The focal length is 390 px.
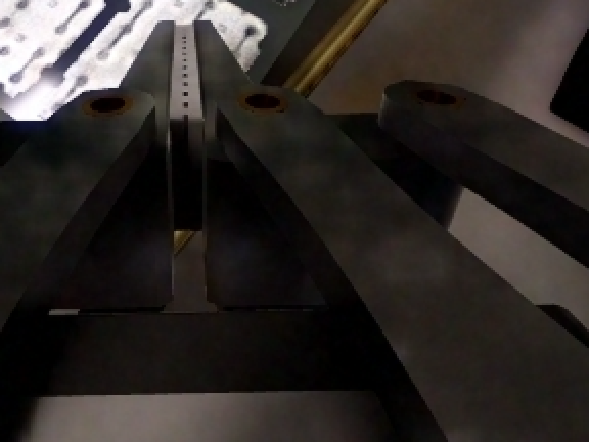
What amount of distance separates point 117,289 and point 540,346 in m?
0.04

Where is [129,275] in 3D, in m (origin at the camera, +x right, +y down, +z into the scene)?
(-0.022, 0.006, 0.050)

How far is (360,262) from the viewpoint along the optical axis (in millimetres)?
28

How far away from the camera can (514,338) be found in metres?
0.03

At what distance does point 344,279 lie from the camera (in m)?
0.03

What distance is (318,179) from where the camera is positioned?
3.4 centimetres

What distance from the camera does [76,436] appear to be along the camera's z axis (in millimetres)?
21

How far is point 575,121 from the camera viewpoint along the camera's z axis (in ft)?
3.73

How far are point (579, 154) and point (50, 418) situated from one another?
0.05 metres

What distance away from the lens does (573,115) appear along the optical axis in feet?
3.68

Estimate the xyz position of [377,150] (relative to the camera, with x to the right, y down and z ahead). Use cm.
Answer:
(0.8, -0.9, 4.8)

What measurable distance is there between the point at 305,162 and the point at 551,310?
0.060 feet

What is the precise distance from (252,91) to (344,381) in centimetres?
3.2

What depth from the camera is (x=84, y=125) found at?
1.37 inches

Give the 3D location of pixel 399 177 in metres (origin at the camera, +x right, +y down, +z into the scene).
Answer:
(0.010, -0.006, 0.049)

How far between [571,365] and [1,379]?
0.093 ft

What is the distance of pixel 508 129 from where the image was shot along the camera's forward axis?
4.4cm
